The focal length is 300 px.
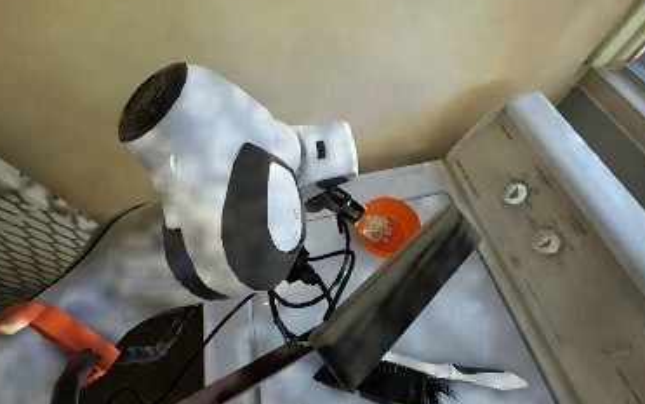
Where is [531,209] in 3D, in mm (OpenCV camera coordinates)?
(365, 13, 506)

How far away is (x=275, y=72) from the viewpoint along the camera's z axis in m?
0.480

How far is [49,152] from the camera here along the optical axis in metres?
0.526

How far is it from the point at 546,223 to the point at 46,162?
0.859 m

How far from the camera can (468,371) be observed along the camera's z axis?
0.451m

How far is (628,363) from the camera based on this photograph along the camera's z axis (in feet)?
1.283

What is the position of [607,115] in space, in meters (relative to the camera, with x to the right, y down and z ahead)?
(0.589, -0.178, 0.585)

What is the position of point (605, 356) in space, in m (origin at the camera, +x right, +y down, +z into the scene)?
(0.402, 0.217, 0.410)

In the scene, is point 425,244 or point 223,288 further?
point 425,244

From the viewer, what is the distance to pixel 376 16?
1.423 feet

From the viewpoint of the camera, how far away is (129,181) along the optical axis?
628 millimetres

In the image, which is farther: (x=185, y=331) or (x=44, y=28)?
(x=185, y=331)

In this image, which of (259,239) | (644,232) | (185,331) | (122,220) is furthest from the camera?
(185,331)

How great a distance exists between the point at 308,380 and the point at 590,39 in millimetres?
807

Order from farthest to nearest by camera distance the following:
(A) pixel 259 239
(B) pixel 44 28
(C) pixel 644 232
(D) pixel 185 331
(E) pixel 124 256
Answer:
(D) pixel 185 331 → (C) pixel 644 232 → (B) pixel 44 28 → (E) pixel 124 256 → (A) pixel 259 239

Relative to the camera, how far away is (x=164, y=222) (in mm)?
219

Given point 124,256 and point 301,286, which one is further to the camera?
point 301,286

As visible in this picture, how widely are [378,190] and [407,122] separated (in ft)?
0.537

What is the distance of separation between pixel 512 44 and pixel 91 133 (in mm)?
745

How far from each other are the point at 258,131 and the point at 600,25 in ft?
2.281

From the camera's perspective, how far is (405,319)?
0.718 ft

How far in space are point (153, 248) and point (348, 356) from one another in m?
0.153

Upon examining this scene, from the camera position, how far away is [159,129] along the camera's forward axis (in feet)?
0.636
